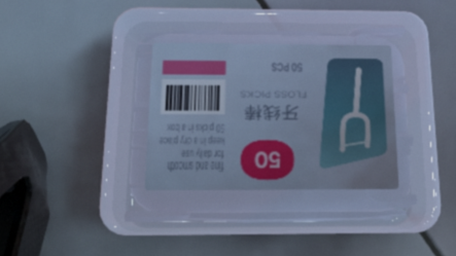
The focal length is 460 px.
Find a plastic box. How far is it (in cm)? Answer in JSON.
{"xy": [342, 159], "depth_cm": 11.0}
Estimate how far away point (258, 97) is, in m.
0.112
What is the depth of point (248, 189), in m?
0.108
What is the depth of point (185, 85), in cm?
11.2
